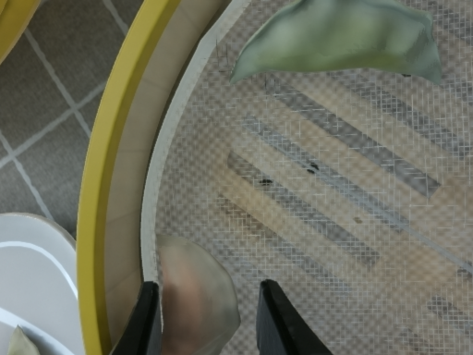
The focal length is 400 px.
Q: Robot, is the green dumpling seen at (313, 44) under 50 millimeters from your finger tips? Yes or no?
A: no
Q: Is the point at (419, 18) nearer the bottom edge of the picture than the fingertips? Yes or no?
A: no
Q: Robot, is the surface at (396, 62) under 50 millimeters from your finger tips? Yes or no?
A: no
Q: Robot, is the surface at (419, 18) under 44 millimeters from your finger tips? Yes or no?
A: no
